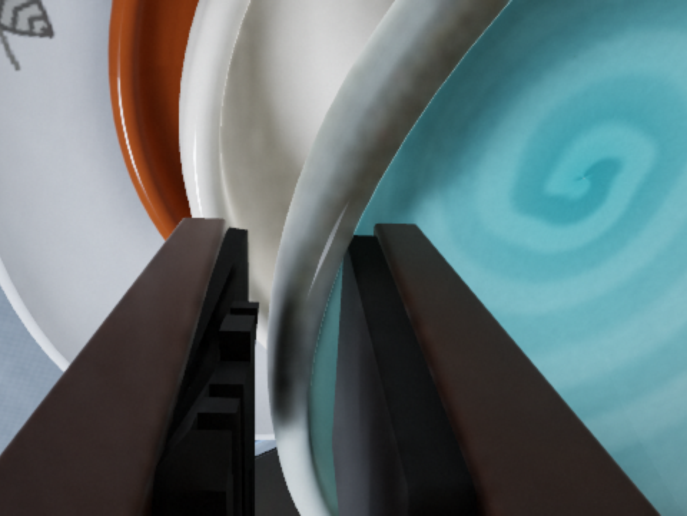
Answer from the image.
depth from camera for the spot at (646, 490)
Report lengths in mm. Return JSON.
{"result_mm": 116}
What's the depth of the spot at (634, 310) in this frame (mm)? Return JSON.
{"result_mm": 121}
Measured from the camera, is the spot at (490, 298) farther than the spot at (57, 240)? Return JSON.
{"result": false}
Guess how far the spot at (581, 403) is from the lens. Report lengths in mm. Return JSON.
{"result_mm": 121}
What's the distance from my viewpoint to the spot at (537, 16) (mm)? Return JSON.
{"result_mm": 81}
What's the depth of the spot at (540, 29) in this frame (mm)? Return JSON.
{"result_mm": 84}
